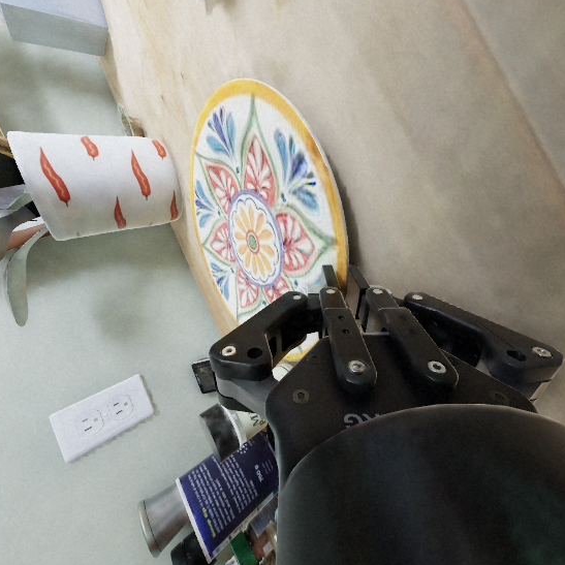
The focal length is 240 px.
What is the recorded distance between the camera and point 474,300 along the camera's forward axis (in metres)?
0.12

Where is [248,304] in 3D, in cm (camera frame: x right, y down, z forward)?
(-4.3, 2.9, 31.1)

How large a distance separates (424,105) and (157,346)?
469 mm

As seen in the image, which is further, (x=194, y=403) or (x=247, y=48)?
(x=194, y=403)

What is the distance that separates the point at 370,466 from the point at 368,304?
0.10 m

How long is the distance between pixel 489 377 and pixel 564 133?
91mm

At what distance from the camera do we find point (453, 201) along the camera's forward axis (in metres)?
0.12

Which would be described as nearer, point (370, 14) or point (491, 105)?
point (491, 105)

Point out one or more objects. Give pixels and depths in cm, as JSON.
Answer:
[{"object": "white container", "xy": [131, 183], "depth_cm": 35.0}]

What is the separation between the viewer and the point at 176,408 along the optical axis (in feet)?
1.34

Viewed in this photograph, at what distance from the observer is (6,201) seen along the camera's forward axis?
363 mm

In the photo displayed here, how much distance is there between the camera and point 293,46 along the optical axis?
0.16m

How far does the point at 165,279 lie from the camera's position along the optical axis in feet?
1.56

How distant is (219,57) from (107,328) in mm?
407

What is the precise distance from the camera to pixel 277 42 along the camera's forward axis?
170 millimetres

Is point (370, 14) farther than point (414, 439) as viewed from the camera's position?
Yes

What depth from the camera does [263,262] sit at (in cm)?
25.9

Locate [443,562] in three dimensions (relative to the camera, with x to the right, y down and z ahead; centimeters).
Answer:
(1.9, 3.3, 2.8)
